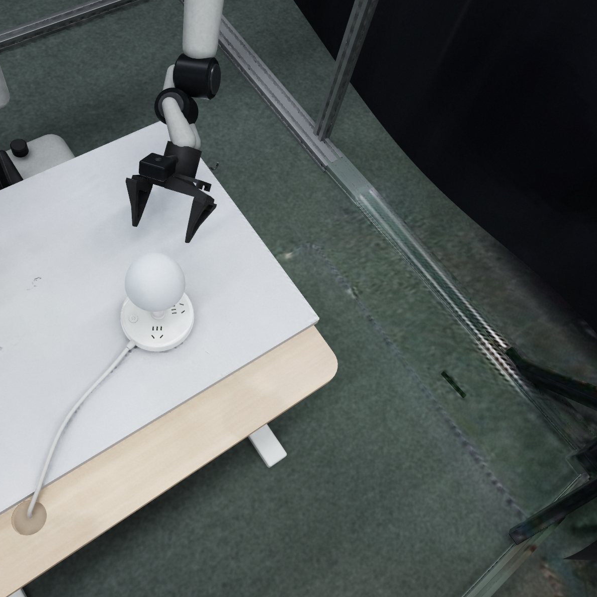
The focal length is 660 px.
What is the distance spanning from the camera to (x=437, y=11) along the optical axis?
68.61 inches

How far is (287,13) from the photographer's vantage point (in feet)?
7.58

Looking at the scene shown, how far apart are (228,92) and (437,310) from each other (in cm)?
96.3

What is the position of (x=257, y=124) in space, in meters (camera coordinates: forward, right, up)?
(2.100, -0.131, 0.553)

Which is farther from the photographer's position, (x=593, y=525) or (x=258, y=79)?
(x=258, y=79)

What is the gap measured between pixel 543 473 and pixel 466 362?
357mm

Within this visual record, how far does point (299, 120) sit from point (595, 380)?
1.19m

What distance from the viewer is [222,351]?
1119 millimetres

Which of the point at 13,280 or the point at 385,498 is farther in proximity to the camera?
the point at 385,498

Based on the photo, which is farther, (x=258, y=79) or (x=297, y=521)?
(x=258, y=79)

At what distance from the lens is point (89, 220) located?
117.1cm

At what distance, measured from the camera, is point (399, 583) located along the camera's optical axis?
64.06 inches

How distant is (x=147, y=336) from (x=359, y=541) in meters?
0.89

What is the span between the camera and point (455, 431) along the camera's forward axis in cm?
180.7

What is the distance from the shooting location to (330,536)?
1642 mm

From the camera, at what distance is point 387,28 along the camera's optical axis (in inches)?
76.12

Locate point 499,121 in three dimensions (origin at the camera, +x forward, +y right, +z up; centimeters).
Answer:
(177.7, 53.7, 47.4)

